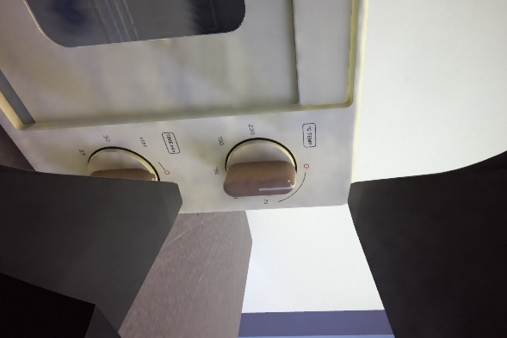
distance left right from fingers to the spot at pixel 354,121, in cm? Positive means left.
-4

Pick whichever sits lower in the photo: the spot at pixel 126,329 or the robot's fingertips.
The spot at pixel 126,329

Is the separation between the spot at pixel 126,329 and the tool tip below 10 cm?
No

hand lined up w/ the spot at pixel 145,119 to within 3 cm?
No

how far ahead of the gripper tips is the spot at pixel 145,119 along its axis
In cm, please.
3

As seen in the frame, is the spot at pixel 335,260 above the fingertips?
No

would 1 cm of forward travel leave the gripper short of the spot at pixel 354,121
Yes

